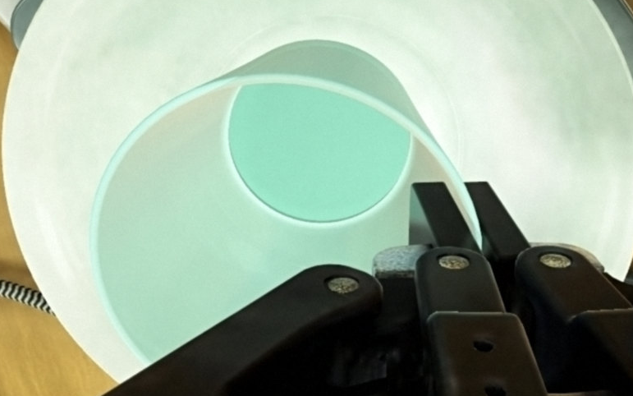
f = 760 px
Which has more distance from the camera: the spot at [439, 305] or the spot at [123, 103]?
spot at [123, 103]
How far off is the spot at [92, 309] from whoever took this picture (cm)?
21.1
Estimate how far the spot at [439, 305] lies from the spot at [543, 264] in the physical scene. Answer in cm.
2.3
